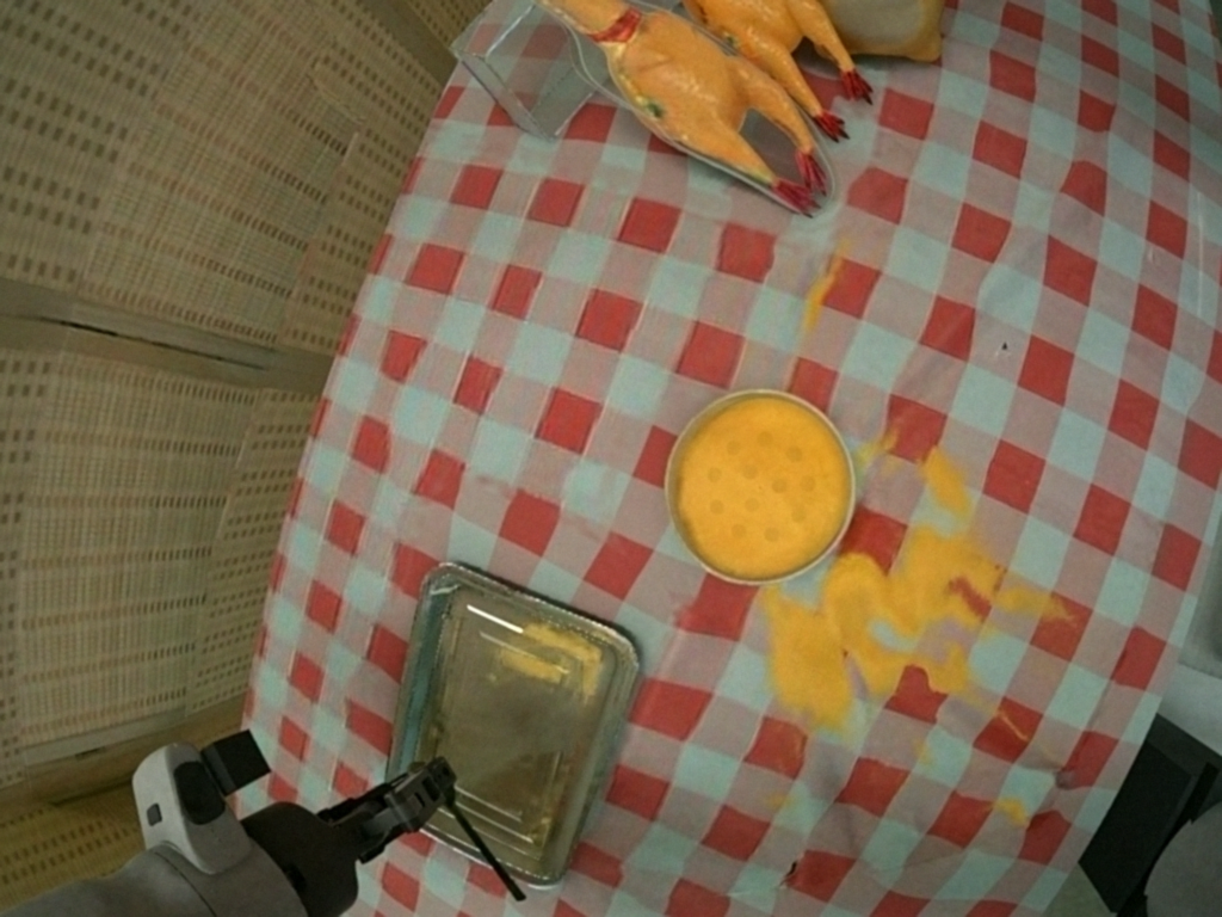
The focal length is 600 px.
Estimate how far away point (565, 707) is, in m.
0.43
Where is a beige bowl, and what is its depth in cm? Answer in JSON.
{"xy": [705, 416], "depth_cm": 36.6}
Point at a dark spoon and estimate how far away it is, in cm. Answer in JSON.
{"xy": [451, 791], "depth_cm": 37.9}
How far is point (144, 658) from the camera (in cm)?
64.1
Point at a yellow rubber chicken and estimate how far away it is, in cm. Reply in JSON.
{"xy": [704, 104], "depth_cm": 33.8}
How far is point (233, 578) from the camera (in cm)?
76.5
